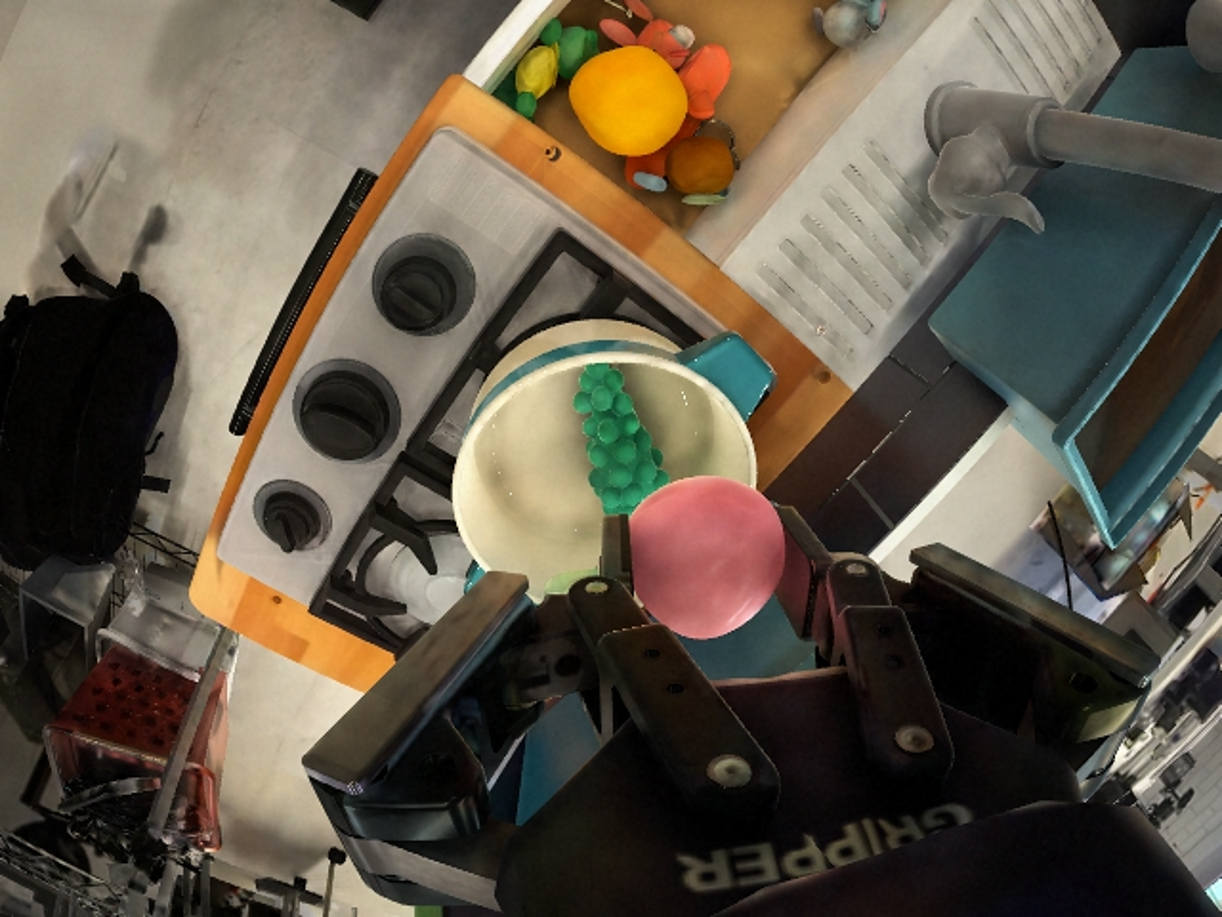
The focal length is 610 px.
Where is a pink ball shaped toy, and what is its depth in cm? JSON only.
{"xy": [715, 564], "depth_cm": 13.4}
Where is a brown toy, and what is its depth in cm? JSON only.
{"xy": [690, 174], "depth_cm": 31.9}
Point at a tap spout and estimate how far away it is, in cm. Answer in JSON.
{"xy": [1146, 142], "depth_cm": 14.0}
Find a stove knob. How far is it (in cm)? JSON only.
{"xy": [279, 520], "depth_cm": 29.3}
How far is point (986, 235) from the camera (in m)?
0.298
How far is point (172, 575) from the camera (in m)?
0.847
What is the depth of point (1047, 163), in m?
0.205
